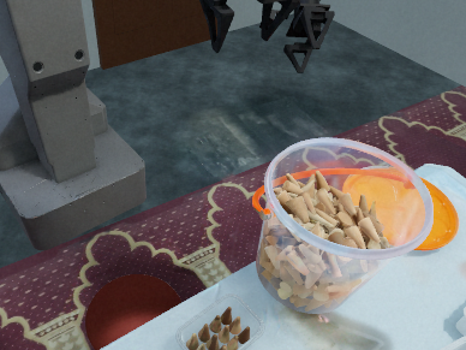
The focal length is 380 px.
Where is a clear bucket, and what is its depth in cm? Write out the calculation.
Location: (344, 172)
Opposite edges: (257, 271), (399, 160)
Apparent size = sqrt((399 - 257)**2 + (271 - 160)**2) = 180 px
True size ~ 25.0 cm
Distance from the camera = focal length * true size / apparent size = 380 * 25.0 / 180 = 52.8 cm
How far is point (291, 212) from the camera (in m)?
0.537
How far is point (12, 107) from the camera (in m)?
1.334
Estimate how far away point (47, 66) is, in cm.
101.4
